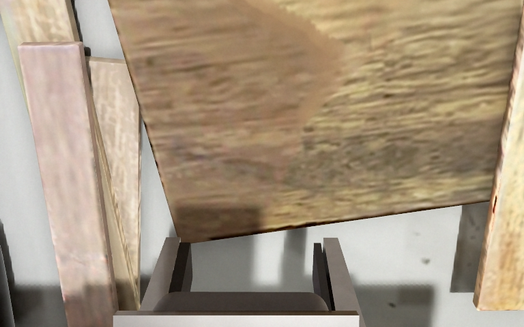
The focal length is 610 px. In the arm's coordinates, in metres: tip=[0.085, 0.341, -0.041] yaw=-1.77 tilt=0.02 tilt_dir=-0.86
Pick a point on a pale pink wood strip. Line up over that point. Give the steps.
Pale pink wood strip: pixel (83, 204)
Spot straight below the gripper: (252, 197)
Error right in the image ≈ -0.059 m
Error up in the image ≈ -0.006 m
Image right, in the arm's axes = (cos(yaw), sin(yaw)) = (cos(-1.77), sin(-1.77)) = (-0.198, -0.980)
Image up, in the arm's axes = (-sin(yaw), cos(yaw)) = (0.980, -0.198)
Move = error right × image right + error up × image up = -0.059 × (-0.198, -0.980) + (-0.006) × (0.980, -0.198) = (0.006, 0.059) m
Target = tip + move = (0.085, 0.341) + (0.006, 0.059) = (0.091, 0.400) m
Length of the move = √(0.006² + 0.059²) = 0.059 m
Lined up before the move (within 0.02 m)? 0.059 ≥ 0.02, so no
